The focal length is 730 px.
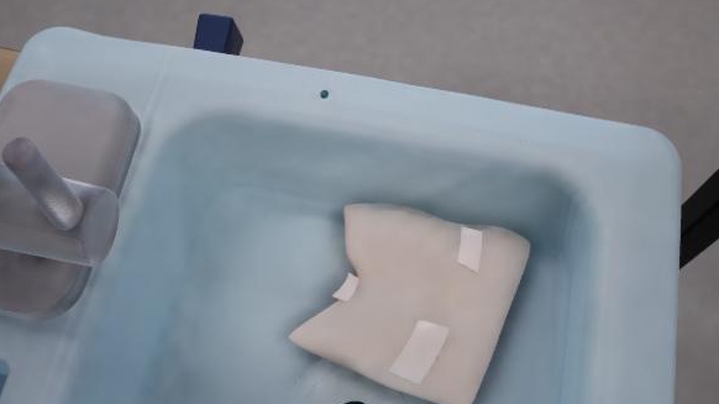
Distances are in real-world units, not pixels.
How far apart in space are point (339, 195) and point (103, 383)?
12.1cm

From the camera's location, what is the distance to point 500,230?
12.28 inches

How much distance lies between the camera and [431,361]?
284 millimetres

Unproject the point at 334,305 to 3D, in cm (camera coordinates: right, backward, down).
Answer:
(-1.0, -29.9, 4.2)

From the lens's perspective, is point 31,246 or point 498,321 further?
point 498,321

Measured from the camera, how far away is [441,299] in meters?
0.30

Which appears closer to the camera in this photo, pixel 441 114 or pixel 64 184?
pixel 64 184

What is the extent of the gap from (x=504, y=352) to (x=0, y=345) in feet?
0.63

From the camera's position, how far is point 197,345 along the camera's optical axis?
0.31m

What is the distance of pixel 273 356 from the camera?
304mm

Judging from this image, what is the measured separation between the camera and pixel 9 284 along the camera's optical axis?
0.816 feet

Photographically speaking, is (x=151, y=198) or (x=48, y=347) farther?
(x=151, y=198)

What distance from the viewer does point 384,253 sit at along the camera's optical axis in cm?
30.3

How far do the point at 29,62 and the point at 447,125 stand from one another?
6.71 inches

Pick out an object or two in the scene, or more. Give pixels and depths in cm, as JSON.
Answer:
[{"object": "gray faucet knob", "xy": [10, 199], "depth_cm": 21.5}]

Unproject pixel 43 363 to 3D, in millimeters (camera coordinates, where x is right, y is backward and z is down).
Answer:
(-107, -248, 55)

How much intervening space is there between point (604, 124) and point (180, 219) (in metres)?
0.17

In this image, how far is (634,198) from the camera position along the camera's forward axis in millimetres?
273
